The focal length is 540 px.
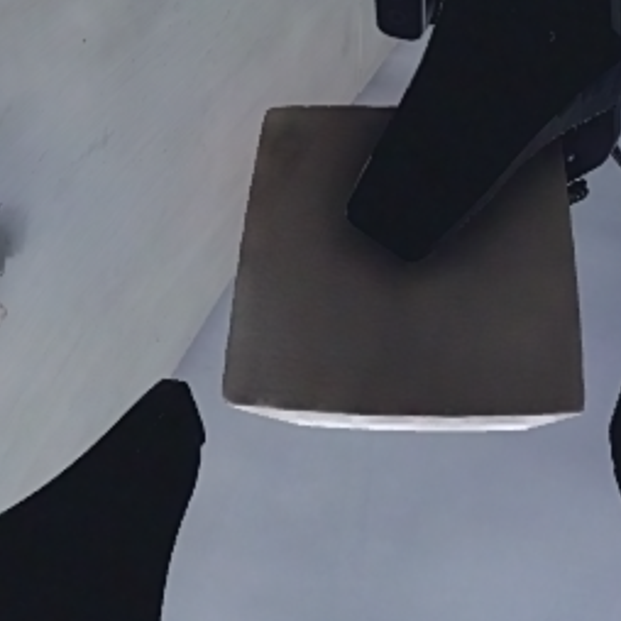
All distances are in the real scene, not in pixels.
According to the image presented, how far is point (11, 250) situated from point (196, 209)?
0.267 m

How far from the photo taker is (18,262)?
0.393 metres

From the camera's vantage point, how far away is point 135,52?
414mm

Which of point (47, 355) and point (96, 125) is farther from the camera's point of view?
point (47, 355)

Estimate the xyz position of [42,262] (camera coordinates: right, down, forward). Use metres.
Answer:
(-0.229, -0.029, 0.420)

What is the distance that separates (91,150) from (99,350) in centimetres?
21.1

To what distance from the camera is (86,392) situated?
53.8 cm

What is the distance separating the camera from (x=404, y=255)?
117mm

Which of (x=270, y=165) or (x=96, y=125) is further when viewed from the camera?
(x=96, y=125)

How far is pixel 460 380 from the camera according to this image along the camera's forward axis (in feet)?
0.364

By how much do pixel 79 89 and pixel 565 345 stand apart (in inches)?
15.93

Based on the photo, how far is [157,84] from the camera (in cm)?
46.0

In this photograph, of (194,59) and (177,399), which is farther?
(194,59)

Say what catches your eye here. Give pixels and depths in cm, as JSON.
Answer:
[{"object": "largest light wooden cube", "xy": [319, 275], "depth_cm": 12.3}]

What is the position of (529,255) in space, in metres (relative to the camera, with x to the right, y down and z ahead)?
(0.050, -0.012, 0.114)

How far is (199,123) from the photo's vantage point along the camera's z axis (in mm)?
549

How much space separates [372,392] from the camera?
0.374ft

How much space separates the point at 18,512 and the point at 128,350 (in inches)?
20.81
